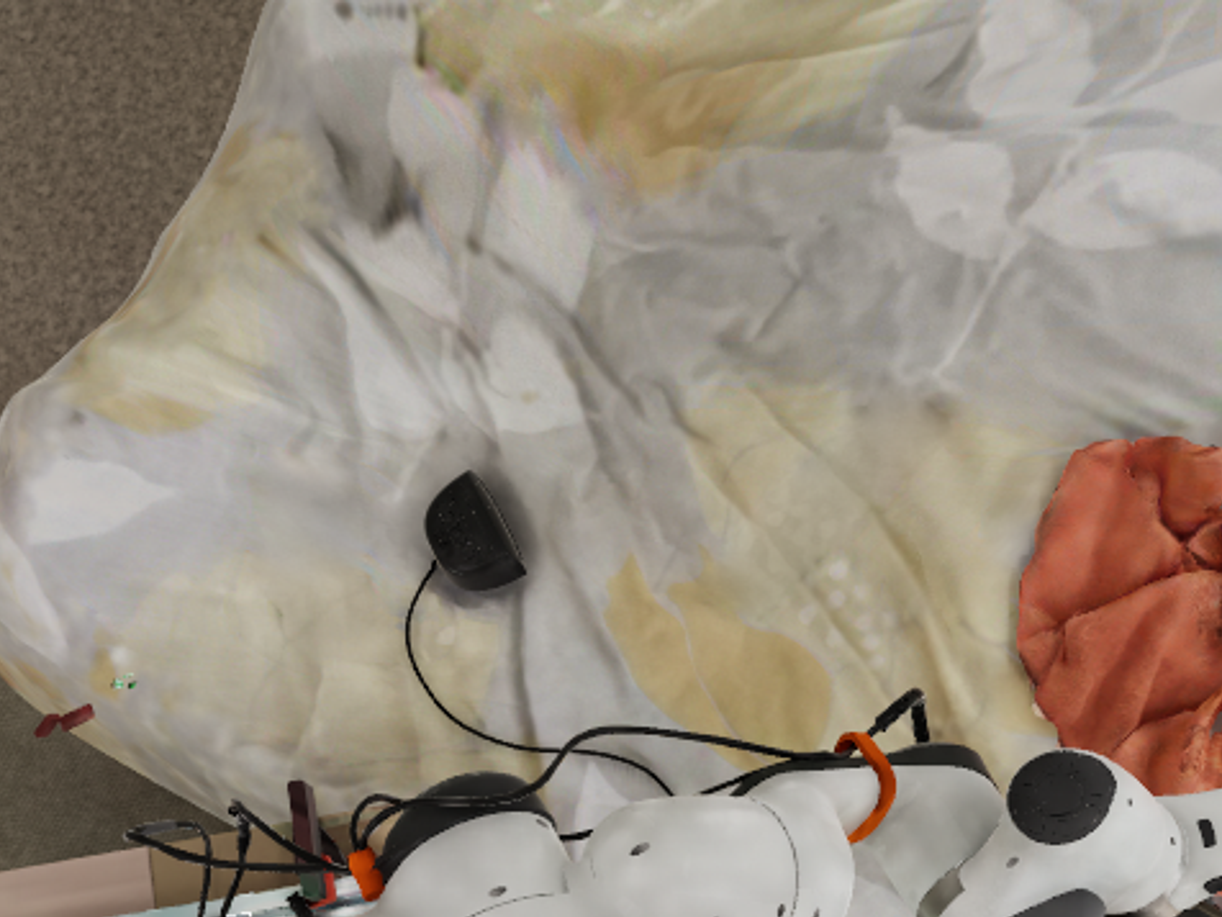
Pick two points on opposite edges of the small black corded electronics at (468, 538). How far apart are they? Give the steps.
Physical size ≈ 9.7 cm
Edge pixels: (443, 488), (493, 588)
Apparent size = √((493 − 443)² + (588 − 488)²) = 112 px
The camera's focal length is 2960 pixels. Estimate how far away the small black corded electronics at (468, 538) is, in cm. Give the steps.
Distance = focal length × physical size ÷ apparent size = 2960 × 9.7 ÷ 112 = 256.4 cm
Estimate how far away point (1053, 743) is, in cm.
240.7
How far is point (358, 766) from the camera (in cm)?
255.7
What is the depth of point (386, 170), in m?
2.647
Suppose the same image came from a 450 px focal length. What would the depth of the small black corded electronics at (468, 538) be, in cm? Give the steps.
Distance = focal length × physical size ÷ apparent size = 450 × 9.7 ÷ 112 = 39.0 cm
